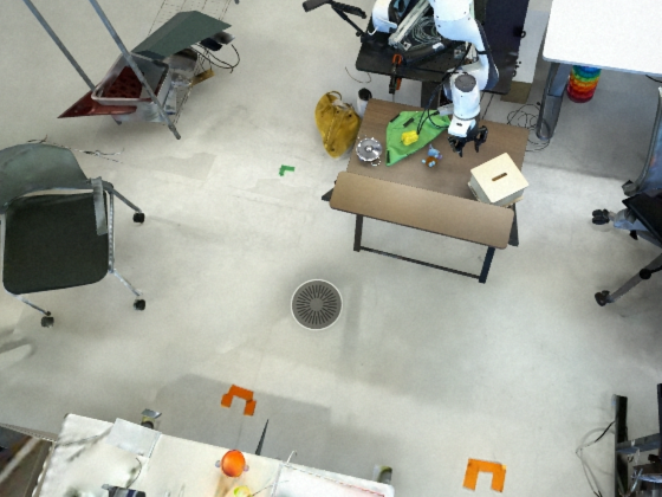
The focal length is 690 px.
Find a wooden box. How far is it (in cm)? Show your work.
Position in the image: (494, 184)
Endpoints: (475, 195), (520, 172)
Size in the image = √((520 - 475)² + (195 - 172)²) = 51 px
Real size ≈ 18.1 cm
Distance = focal length × real size / size in the image = 690 × 18.1 / 51 = 244.9 cm
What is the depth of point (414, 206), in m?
2.449
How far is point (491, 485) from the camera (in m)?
2.822
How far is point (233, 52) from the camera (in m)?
3.839
